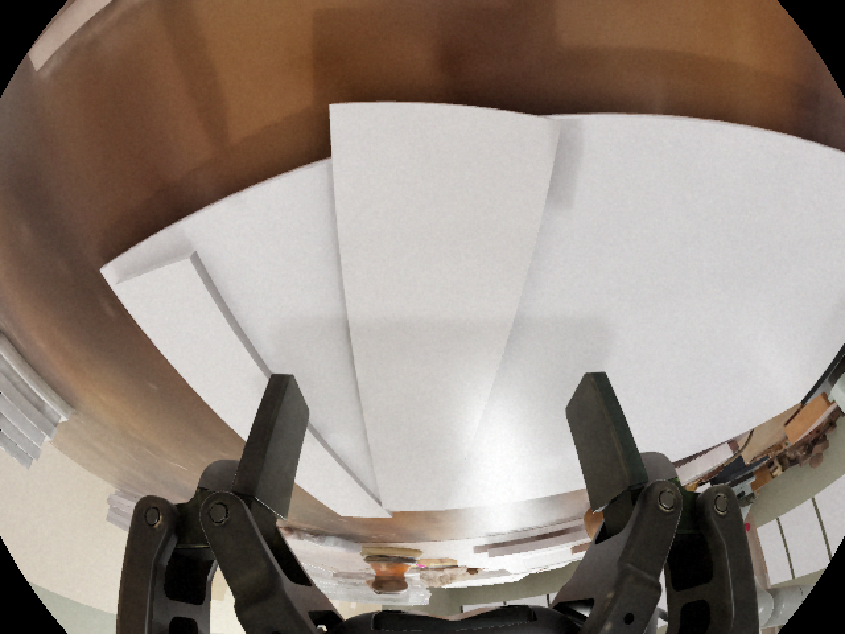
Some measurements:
Sighting down the gripper, is the white trim strip at (427,190) within 3 centimetres of that line?
A. Yes B. No
B
Robot hand: nearer to the stacked panel at (66,410) or to pixel (699,418)?
A. pixel (699,418) B. the stacked panel at (66,410)
A
how much distance between gripper fingers and pixel (292,20)
A. 11 centimetres B. 16 centimetres C. 6 centimetres D. 8 centimetres
A
Is pixel (634,53) on the left or right of the gripper as seen in the photo?
A. right B. left
A
